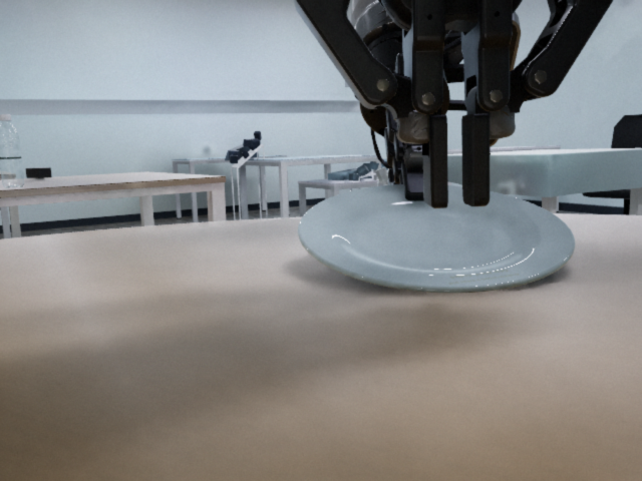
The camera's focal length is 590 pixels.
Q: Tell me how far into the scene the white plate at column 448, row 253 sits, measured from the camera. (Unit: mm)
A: 322 millimetres
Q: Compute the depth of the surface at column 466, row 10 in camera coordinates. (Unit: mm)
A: 230 millimetres
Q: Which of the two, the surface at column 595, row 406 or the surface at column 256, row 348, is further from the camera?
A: the surface at column 256, row 348
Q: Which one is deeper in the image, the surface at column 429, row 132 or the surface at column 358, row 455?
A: the surface at column 429, row 132
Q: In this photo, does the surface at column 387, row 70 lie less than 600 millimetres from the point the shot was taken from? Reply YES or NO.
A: YES
